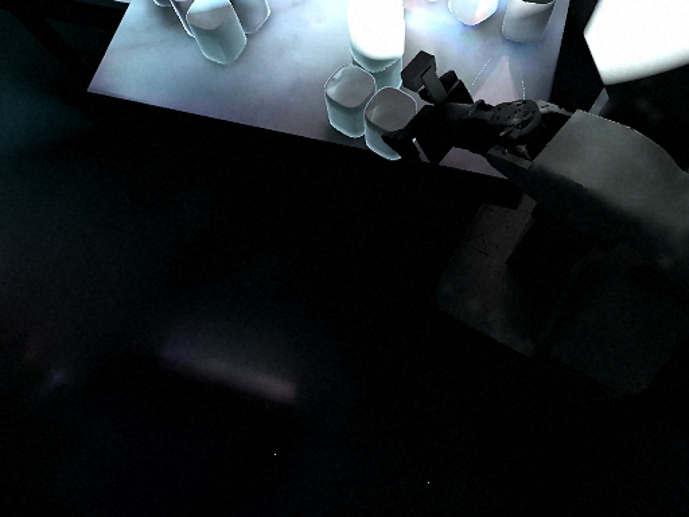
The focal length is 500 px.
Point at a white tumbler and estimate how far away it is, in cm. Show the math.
Location: (207, 16)
Edge pixels: (196, 40), (237, 19)
Size in pixels = sqrt((237 - 196)**2 + (40 - 19)**2) = 46 px
True size ~ 8.2 cm
Depth = focal length * true size / size in pixels = 500 * 8.2 / 46 = 89.1 cm
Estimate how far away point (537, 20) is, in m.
0.838
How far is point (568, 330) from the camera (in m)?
1.092
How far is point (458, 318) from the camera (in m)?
1.261
